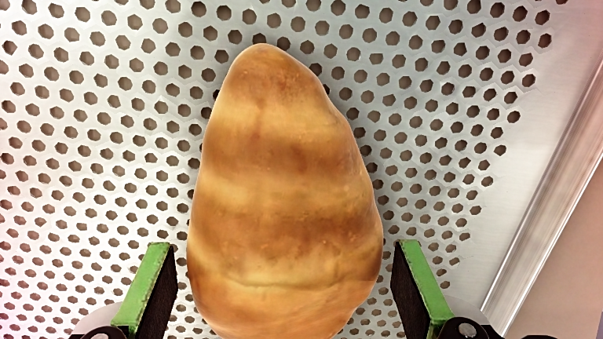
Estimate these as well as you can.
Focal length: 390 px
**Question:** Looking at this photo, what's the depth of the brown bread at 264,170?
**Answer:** The camera is 11 centimeters from the brown bread at 264,170.

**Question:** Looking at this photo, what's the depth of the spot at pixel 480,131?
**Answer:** The camera is 15 centimeters from the spot at pixel 480,131.

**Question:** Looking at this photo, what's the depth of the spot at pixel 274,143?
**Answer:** The camera is 11 centimeters from the spot at pixel 274,143.

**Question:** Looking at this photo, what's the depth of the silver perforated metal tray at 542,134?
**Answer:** The camera is 15 centimeters from the silver perforated metal tray at 542,134.

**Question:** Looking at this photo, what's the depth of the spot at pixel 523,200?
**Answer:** The camera is 17 centimeters from the spot at pixel 523,200.

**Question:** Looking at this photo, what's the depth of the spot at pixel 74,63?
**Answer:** The camera is 13 centimeters from the spot at pixel 74,63.

